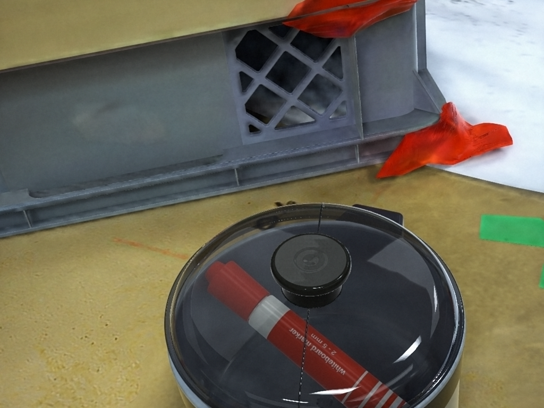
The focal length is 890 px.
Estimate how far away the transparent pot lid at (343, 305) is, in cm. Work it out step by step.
True size: about 12.1 cm
Edge pixels: (165, 305), (463, 305)
Size in the image = 463 - 165 = 298 px
Distance = focal length * true size / size in the image = 890 * 12.1 / 298 = 36.1 cm
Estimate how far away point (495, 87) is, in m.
0.59
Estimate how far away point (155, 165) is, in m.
0.54
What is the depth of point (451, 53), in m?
0.63
